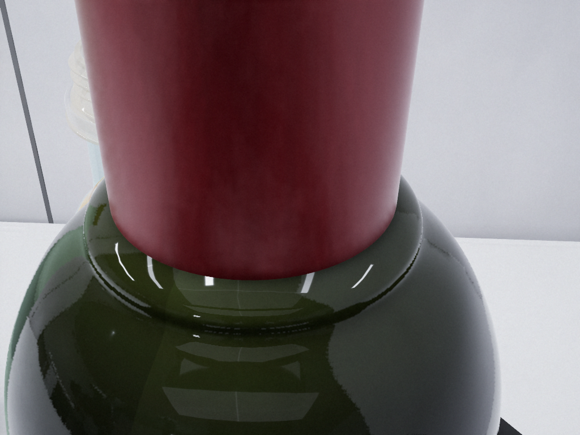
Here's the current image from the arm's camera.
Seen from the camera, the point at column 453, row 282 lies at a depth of 71 mm.
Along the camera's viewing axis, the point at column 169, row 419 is 58 mm out.
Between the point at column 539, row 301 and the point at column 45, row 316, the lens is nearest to the point at column 45, row 316.
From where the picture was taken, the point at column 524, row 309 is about 354 mm away.
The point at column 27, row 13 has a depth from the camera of 329 mm.
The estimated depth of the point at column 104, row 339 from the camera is 62 mm.
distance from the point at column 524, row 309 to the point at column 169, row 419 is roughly 327 mm
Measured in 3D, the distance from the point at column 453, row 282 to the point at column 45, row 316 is 42 mm.
